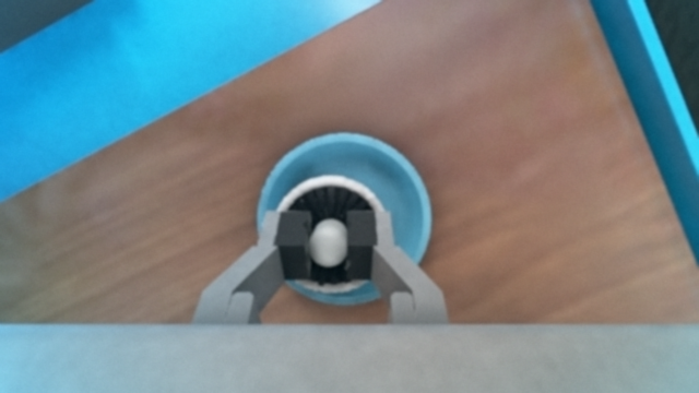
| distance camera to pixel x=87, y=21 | 7.9 inches |
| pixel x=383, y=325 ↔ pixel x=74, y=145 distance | 8.4 inches |
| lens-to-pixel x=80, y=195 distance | 6.8 inches |
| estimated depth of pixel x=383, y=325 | 3.3 inches |
